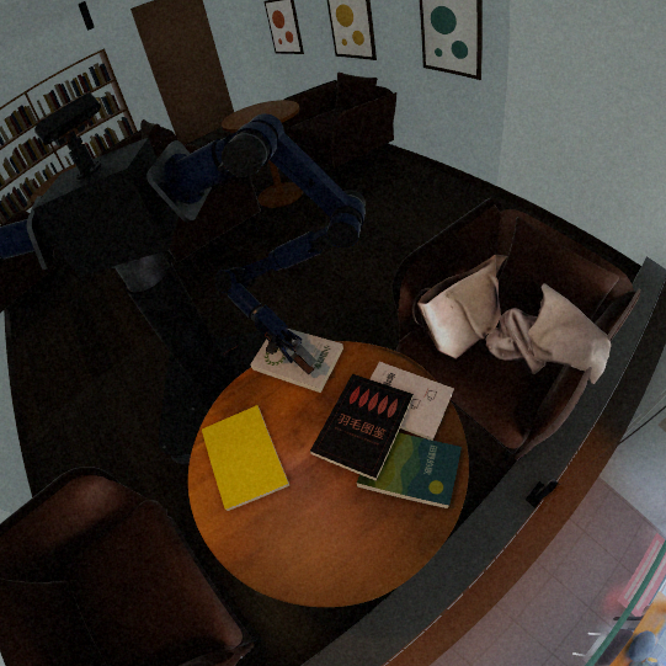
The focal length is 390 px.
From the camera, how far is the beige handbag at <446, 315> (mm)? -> 1337 millimeters
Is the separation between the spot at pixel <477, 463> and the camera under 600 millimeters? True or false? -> false
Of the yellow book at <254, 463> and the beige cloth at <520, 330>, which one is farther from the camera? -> the beige cloth
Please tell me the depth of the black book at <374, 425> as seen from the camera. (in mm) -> 883 millimeters
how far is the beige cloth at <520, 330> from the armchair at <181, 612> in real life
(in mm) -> 1513 millimeters
